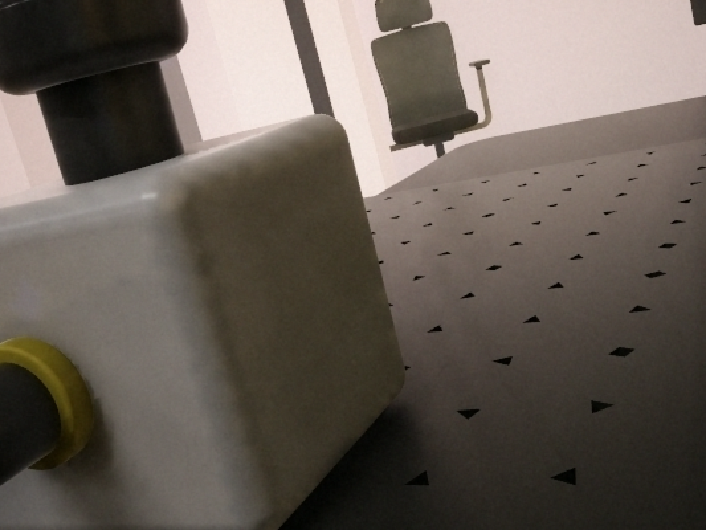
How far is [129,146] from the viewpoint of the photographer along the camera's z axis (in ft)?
0.612

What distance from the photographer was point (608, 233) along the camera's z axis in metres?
0.330

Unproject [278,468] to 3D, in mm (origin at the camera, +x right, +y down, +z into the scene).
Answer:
(-14, 38, 170)

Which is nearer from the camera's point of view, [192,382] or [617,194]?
[192,382]

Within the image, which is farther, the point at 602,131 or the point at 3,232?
the point at 602,131

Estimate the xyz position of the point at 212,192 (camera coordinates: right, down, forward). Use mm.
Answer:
(-25, -13, 162)

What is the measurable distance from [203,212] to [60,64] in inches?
1.73

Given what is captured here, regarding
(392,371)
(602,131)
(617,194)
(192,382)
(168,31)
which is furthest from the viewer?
(602,131)

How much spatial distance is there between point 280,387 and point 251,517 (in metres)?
0.024

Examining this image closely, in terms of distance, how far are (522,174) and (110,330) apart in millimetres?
365

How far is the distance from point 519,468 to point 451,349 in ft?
0.257

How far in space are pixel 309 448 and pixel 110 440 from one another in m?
0.038

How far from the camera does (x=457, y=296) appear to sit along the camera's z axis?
30.2 centimetres

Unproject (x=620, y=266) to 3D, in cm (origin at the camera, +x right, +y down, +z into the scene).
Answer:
(8.4, 0.1, 28.7)

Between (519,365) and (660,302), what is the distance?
1.86 inches

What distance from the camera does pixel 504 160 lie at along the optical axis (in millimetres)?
663

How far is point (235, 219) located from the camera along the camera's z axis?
16.7 cm

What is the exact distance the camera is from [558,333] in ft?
0.799

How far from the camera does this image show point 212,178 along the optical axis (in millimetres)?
164

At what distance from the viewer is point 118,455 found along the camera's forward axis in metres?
0.175

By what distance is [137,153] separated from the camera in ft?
0.614

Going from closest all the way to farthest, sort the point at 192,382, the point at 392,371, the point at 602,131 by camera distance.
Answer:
1. the point at 192,382
2. the point at 392,371
3. the point at 602,131

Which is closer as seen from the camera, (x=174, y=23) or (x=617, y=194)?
(x=174, y=23)
